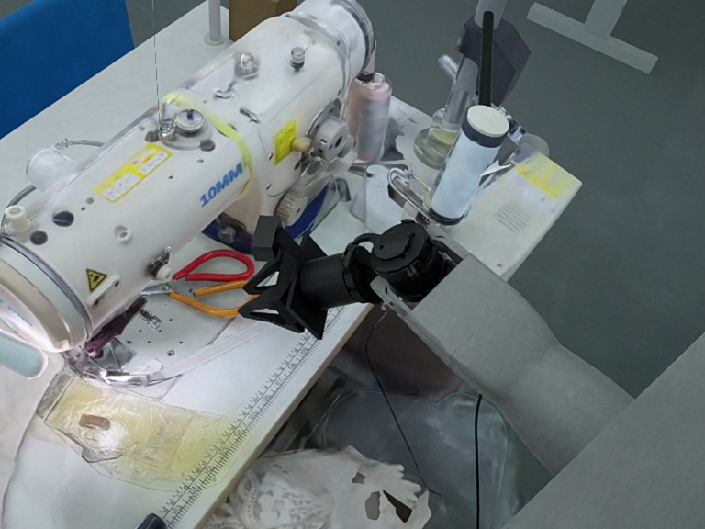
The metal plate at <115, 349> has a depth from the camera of 83.4 cm.
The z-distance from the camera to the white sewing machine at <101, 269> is 63.6 cm.
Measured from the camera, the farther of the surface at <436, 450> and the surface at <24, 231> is the surface at <436, 450>.
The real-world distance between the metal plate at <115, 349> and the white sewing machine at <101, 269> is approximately 22.5 cm.
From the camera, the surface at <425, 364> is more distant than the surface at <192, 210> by 71.2 cm.
